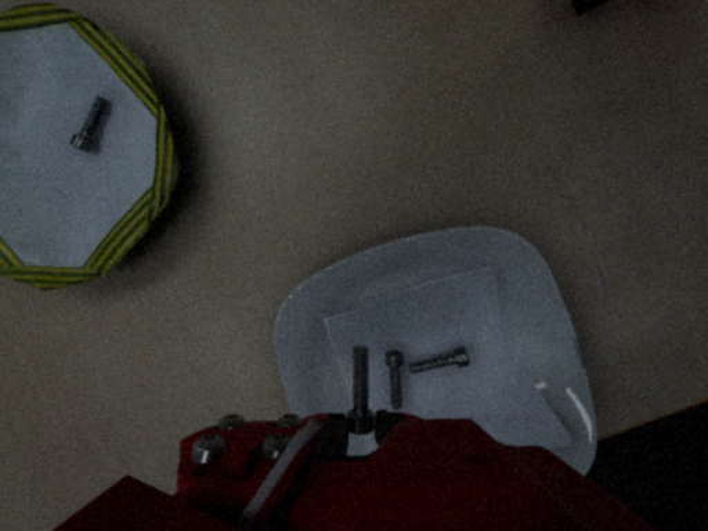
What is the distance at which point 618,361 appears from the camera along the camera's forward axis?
191 millimetres

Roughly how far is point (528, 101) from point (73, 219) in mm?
265

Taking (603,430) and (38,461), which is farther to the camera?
(38,461)

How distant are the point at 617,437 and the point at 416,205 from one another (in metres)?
1.077

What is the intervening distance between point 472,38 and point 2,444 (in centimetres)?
38.6

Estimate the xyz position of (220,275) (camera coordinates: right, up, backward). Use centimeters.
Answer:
(-8.0, -0.6, -20.9)

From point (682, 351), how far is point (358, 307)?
176 millimetres

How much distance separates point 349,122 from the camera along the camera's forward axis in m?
0.195

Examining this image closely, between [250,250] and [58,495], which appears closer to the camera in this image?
[250,250]

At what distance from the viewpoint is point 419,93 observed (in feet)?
0.625

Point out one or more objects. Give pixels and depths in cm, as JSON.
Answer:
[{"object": "white plate", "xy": [542, 304], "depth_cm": 17.0}]

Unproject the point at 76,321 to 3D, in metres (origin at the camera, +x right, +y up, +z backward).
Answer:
(-0.175, -0.035, -0.220)

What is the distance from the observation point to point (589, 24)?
7.09 inches

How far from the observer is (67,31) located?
0.180m

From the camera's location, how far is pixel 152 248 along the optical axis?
21.2 cm

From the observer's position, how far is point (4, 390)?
0.229m

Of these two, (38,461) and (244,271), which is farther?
(38,461)

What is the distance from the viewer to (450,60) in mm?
188
